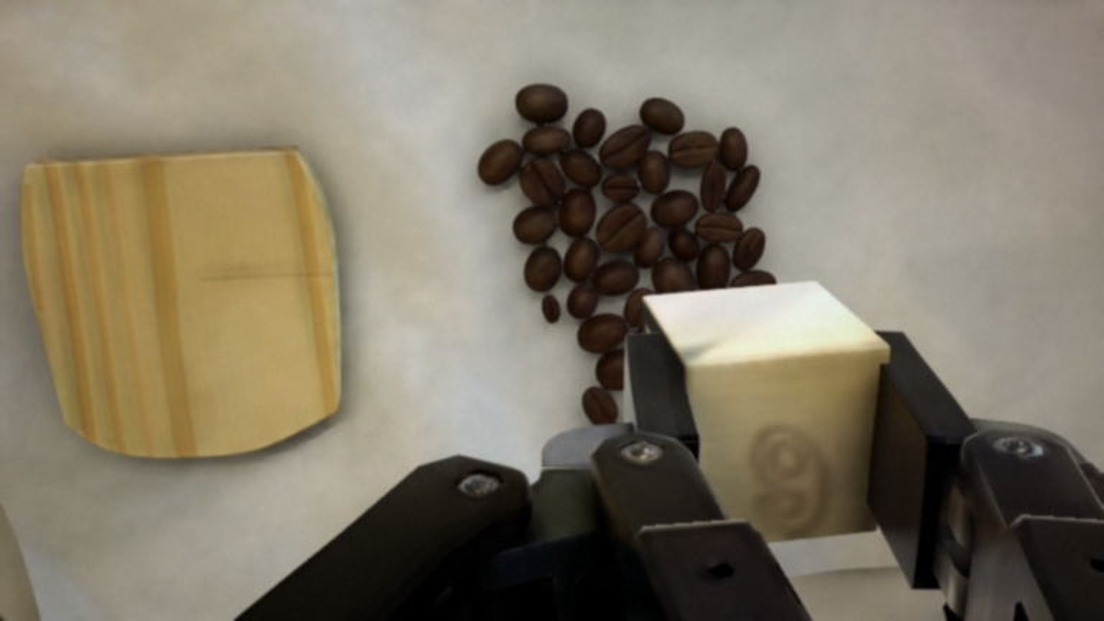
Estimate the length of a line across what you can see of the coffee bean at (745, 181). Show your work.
Physical size ≈ 1.1 cm
Edge pixels: (728, 211), (756, 165)
Size in pixels = √((756 - 728)² + (211 - 165)²) = 54 px
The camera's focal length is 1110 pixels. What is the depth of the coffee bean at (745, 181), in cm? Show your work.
Depth = focal length × physical size / size in pixels = 1110 × 1.1 / 54 = 22.6 cm
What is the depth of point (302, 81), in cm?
23.2
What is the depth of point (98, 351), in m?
0.24
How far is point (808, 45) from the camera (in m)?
0.24
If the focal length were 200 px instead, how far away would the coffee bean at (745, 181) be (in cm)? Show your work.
Depth = focal length × physical size / size in pixels = 200 × 1.1 / 54 = 4.1 cm
